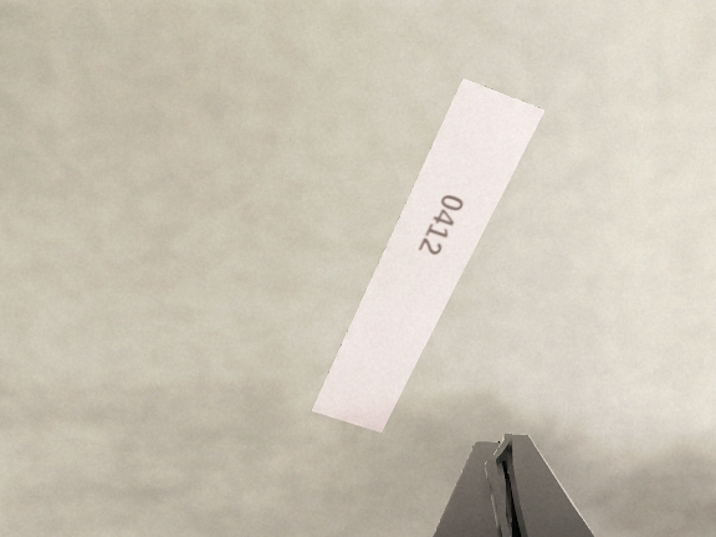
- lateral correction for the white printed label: left
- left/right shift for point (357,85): 2.0 cm to the left
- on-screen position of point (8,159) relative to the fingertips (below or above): above
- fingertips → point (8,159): 8.2 cm
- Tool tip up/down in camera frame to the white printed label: up
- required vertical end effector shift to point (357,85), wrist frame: 4.9 cm up
